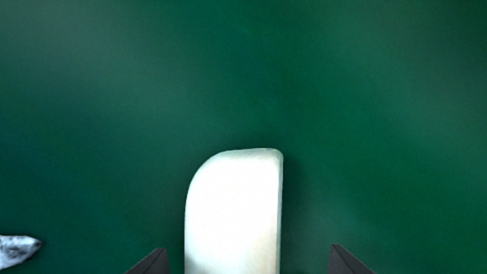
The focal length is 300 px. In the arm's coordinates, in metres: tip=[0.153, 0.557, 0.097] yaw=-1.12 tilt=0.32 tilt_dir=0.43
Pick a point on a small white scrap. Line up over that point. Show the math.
Small white scrap: pixel (9, 247)
Where the gripper would land: (248, 231)
Gap right in the image ≈ -0.106 m
Gap up in the image ≈ -0.005 m
Image right, in the arm's axes = (cos(yaw), sin(yaw)) = (cos(-1.12), sin(-1.12)) = (0.436, -0.900)
Image up, in the arm's axes = (-sin(yaw), cos(yaw)) = (0.900, 0.436)
Move = gap right * image right + gap up * image up = -0.106 * (0.436, -0.900) + (-0.005) * (0.900, 0.436) = (-0.051, 0.093) m
Target = tip + move = (0.153, 0.557) + (-0.051, 0.093) = (0.102, 0.650) m
Length of the move = sqrt((-0.051)^2 + 0.093^2) = 0.106 m
Lined up to begin with (within 0.02 m)? 0.106 >= 0.02, so no
